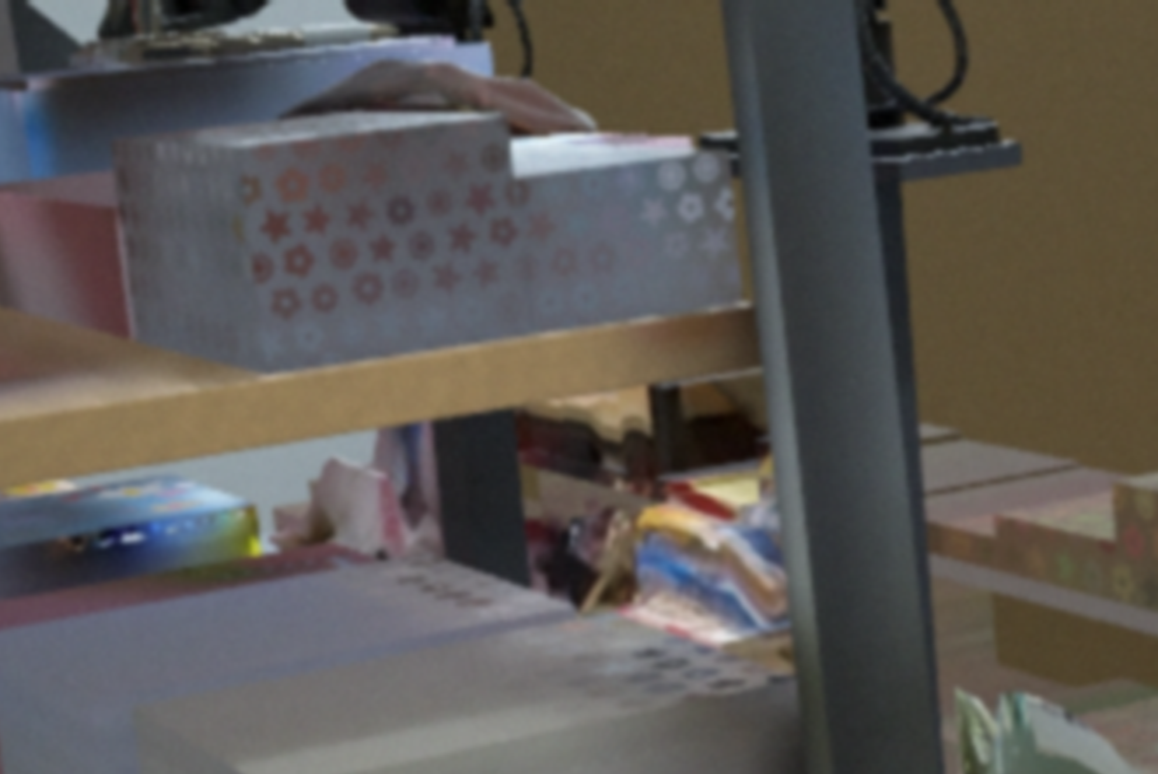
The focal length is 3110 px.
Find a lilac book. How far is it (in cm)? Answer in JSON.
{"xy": [365, 604], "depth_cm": 135.0}
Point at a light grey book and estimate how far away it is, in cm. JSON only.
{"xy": [620, 684], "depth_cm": 118.4}
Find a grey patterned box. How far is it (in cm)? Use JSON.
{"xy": [267, 271], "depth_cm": 105.5}
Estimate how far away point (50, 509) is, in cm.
180.6
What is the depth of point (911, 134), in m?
1.634
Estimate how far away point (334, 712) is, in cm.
118.0
